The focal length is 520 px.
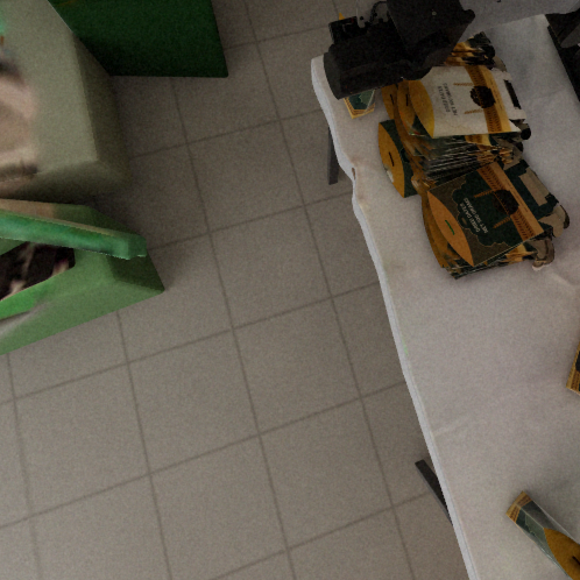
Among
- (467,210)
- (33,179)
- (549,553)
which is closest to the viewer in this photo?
(549,553)

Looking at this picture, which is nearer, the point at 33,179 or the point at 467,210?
the point at 467,210

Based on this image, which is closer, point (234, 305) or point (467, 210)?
point (467, 210)

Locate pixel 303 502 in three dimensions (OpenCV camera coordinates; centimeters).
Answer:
(5.8, 56.6, 160.9)

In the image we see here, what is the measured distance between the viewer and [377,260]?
2.974ft

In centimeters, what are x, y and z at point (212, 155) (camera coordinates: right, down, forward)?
(-24.1, -44.0, 169.0)

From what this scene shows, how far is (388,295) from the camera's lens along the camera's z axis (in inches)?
35.08

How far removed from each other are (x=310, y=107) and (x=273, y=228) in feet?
1.40

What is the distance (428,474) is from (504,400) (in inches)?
25.74

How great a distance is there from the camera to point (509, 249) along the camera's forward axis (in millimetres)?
818

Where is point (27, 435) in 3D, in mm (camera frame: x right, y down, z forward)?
(-685, 362, 1670)

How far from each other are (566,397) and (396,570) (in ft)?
3.06

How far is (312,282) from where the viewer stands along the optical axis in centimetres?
164.4

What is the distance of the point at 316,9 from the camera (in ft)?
5.58

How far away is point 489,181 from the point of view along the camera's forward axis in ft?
2.78

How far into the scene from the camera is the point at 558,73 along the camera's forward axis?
34.96 inches

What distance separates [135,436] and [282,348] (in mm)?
452

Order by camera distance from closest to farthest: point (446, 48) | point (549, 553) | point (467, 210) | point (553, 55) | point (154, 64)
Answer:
1. point (446, 48)
2. point (549, 553)
3. point (467, 210)
4. point (553, 55)
5. point (154, 64)

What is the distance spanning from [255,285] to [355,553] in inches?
30.86

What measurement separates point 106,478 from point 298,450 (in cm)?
51.5

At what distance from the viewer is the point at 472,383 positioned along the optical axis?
0.87m

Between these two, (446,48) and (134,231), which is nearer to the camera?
(446,48)

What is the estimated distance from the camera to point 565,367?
85.8 cm
